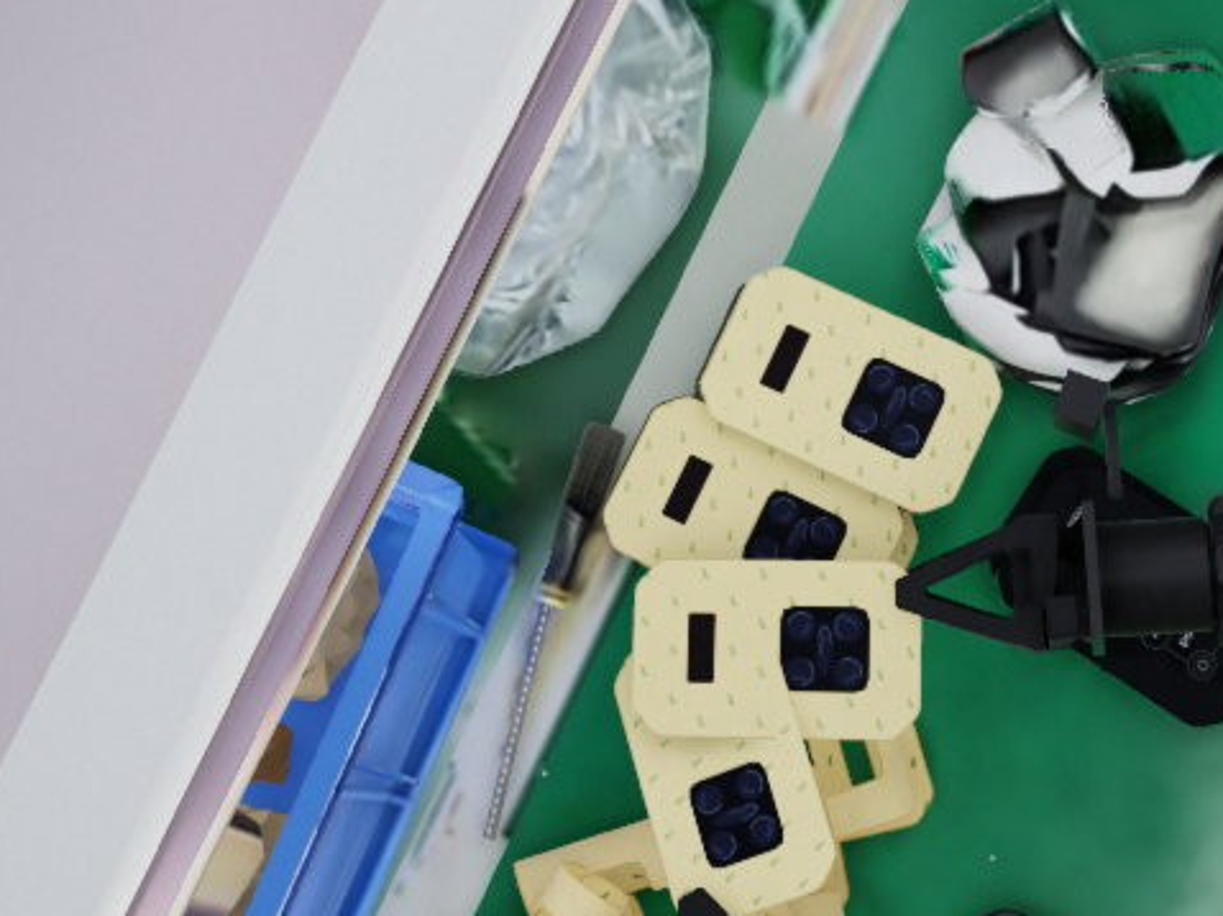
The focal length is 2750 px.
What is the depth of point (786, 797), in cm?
137.1
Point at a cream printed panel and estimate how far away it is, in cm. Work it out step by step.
Location: (697, 684)
Edge pixels: (632, 648), (920, 651)
Apparent size = √((920 - 632)² + (651 - 648)²) = 288 px
True size ≈ 14.6 cm
Distance = focal length × true size / apparent size = 2750 × 14.6 / 288 = 139.4 cm
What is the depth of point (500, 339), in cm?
155.2
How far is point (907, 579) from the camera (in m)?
1.39
